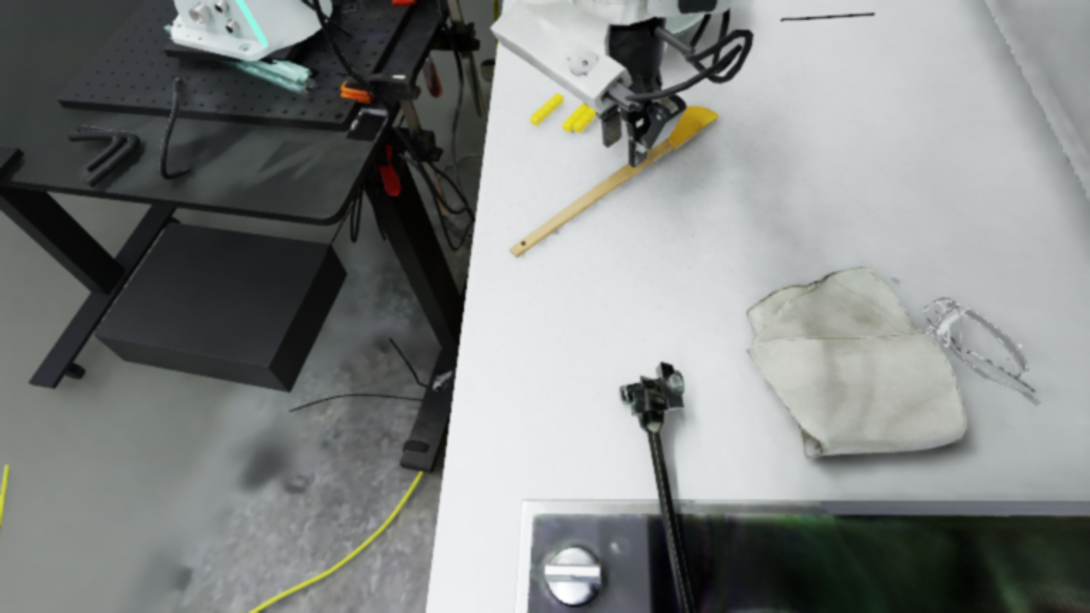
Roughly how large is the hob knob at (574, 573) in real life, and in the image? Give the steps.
Real size ≈ 4.2 cm
Edges: (574, 546), (574, 606)
Apparent size = 606 − 546 = 60 px
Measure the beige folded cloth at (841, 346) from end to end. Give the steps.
Real size ≈ 17.0 cm
Edges: (807, 283), (900, 451)
Apparent size = √((900 − 807)² + (451 − 283)²) = 192 px
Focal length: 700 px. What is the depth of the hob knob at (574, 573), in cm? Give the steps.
Distance from the camera = focal length × real size / apparent size = 700 × 4.2 / 60 = 49.0 cm
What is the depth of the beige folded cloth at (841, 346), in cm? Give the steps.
Distance from the camera = focal length × real size / apparent size = 700 × 17.0 / 192 = 62.0 cm
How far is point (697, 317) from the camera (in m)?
0.648
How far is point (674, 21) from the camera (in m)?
0.822
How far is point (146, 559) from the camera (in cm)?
148.3
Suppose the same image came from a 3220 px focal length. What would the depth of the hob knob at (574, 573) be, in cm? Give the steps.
Distance from the camera = focal length × real size / apparent size = 3220 × 4.2 / 60 = 225.4 cm
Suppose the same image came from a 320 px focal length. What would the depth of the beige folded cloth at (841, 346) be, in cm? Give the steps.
Distance from the camera = focal length × real size / apparent size = 320 × 17.0 / 192 = 28.3 cm
